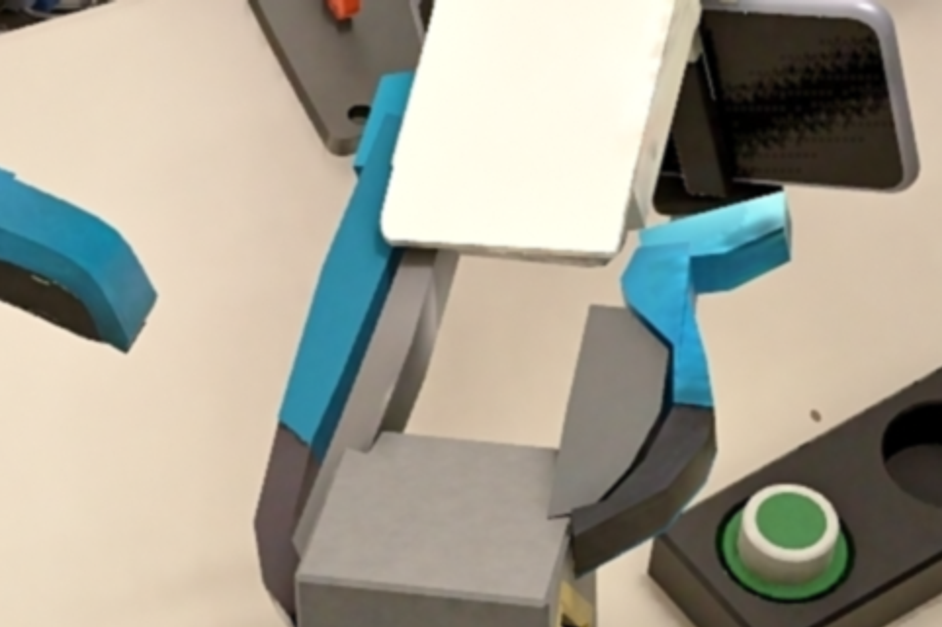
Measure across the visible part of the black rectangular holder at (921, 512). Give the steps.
True size ≈ 6.8 cm
Edge pixels: (813, 438), (912, 610)
Apparent size = √((912 − 813)² + (610 − 438)²) = 198 px
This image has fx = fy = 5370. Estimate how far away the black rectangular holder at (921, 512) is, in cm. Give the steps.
Depth = focal length × true size ÷ apparent size = 5370 × 6.8 ÷ 198 = 184.4 cm
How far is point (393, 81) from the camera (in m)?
1.548
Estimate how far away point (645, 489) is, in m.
1.454
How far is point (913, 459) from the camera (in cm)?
185.4
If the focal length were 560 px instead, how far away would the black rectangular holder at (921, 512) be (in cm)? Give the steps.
Depth = focal length × true size ÷ apparent size = 560 × 6.8 ÷ 198 = 19.2 cm
